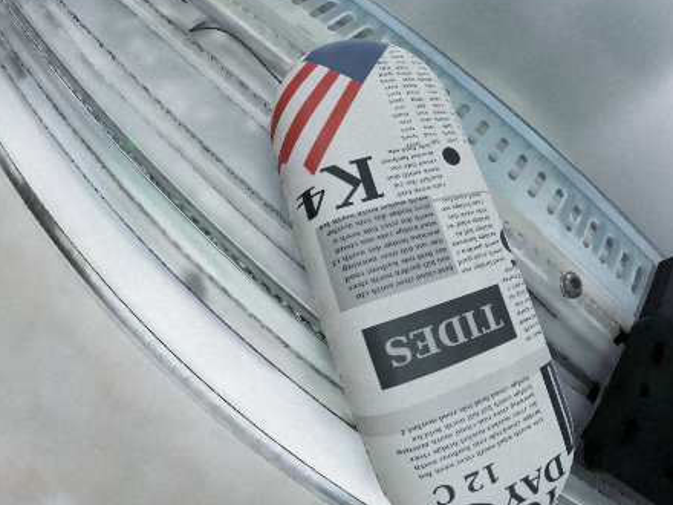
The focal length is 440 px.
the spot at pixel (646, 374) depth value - 13 centimeters
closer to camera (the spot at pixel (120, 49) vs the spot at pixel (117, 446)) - the spot at pixel (117, 446)
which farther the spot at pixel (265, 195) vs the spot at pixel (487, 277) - the spot at pixel (265, 195)
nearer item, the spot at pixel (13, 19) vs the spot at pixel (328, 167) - the spot at pixel (328, 167)
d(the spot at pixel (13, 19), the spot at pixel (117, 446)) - 21 centimeters
